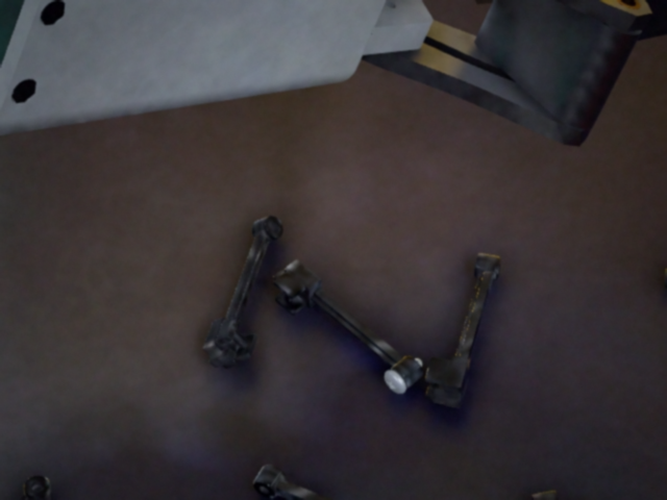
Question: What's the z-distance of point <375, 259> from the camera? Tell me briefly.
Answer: Estimated at 0.703 metres.

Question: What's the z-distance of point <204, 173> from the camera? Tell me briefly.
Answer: Estimated at 0.724 metres.

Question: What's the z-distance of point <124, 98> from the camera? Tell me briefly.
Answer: Estimated at 0.471 metres.

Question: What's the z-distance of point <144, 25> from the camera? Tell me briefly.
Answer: Estimated at 0.461 metres.

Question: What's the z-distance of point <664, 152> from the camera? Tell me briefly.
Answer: Estimated at 0.723 metres.

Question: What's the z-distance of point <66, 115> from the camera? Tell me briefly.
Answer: Estimated at 0.463 metres.

